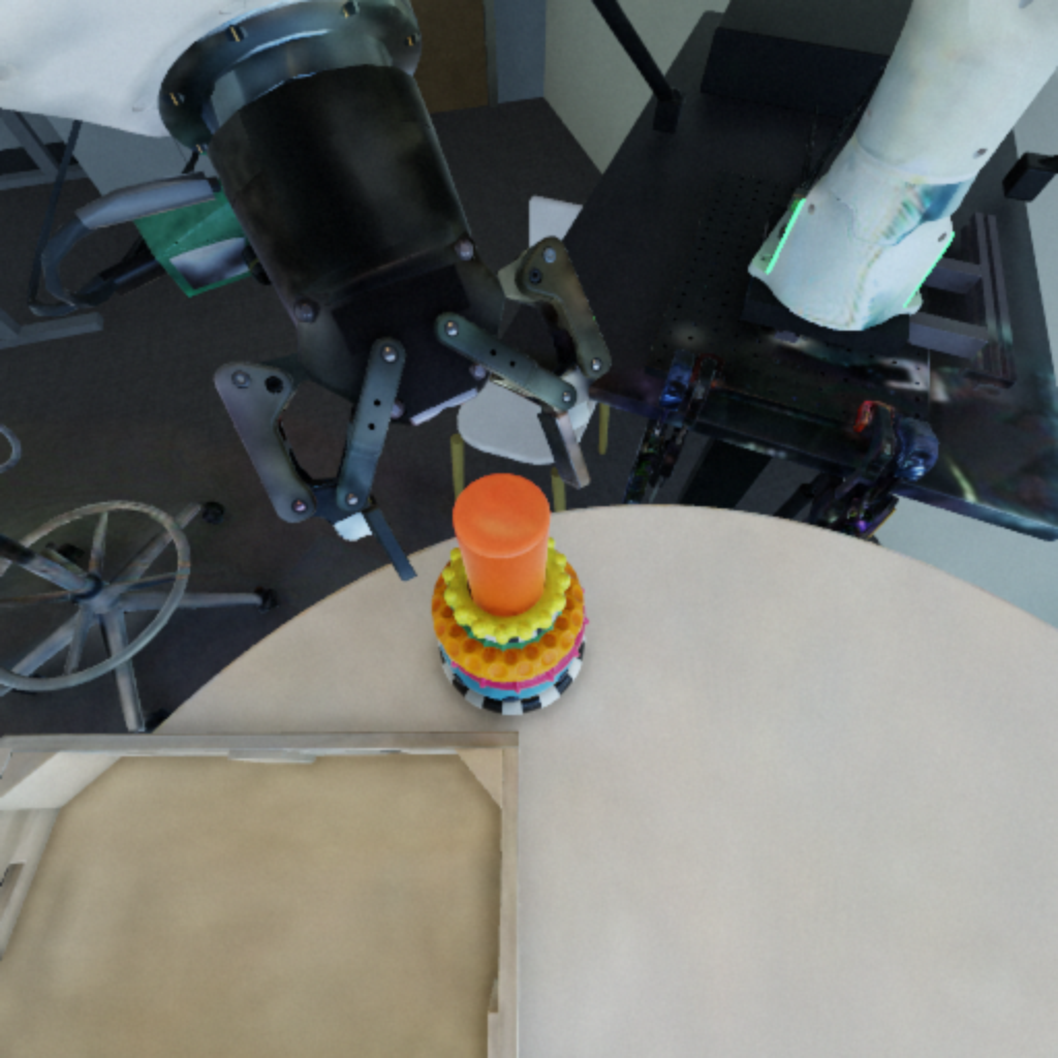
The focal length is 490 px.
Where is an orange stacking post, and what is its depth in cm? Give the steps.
Location: (499, 534)
Endpoints: (458, 544), (547, 544)
Apparent size = 547 - 458 = 89 px
Real size ~ 3.5 cm
Depth = focal length * real size / apparent size = 490 * 3.5 / 89 = 19.3 cm
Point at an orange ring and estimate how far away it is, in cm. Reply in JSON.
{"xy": [472, 651], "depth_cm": 26.1}
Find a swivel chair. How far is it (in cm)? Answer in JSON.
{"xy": [94, 600], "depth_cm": 121.5}
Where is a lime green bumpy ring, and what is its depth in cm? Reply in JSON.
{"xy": [556, 558], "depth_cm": 25.5}
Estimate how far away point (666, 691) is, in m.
0.349
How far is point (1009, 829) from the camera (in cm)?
31.0
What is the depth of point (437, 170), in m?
0.160
